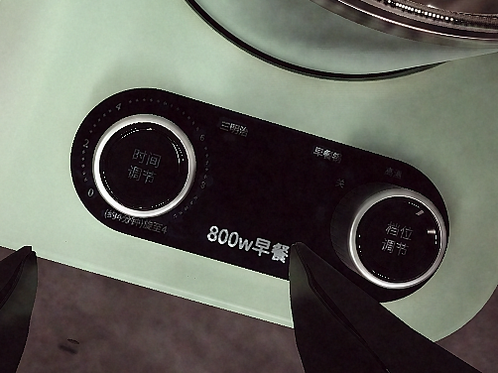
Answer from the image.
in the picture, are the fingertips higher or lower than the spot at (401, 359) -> Higher.
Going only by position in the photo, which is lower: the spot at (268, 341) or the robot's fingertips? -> The spot at (268, 341).
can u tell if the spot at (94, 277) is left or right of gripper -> Left.
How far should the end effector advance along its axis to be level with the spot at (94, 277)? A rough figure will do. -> 10 cm.
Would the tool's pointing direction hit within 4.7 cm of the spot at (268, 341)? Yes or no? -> No.
